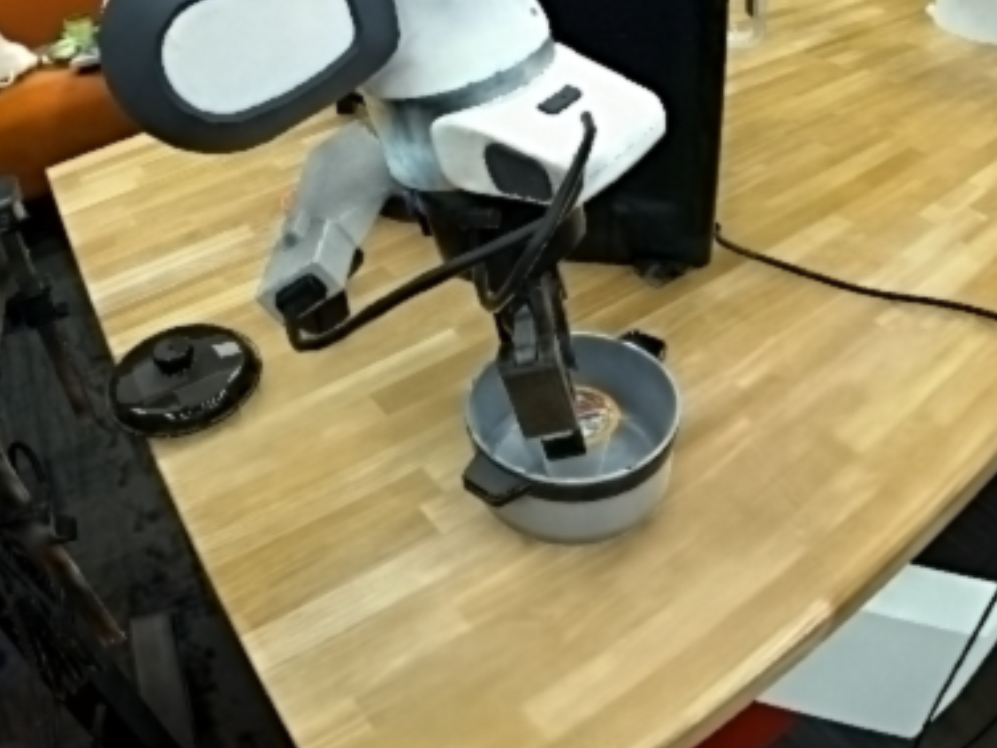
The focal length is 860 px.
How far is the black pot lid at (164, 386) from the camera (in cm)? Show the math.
Physical size ≈ 12.1 cm
Edges: (106, 406), (259, 355)
Apparent size = √((259 − 106)² + (406 − 355)²) = 161 px
Distance from the camera = focal length × physical size / apparent size = 860 × 12.1 / 161 = 64.6 cm
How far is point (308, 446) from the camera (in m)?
0.558
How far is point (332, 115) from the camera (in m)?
0.997
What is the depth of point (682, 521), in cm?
47.6
